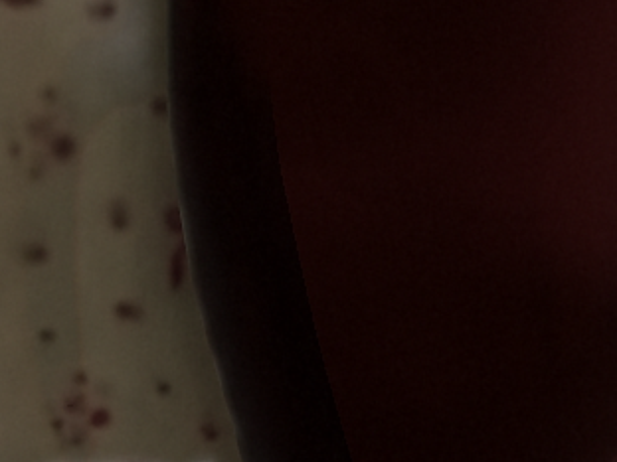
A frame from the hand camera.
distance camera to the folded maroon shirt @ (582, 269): 0.10m
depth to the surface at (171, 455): 0.14m
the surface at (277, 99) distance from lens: 0.08m
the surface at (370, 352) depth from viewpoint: 0.09m
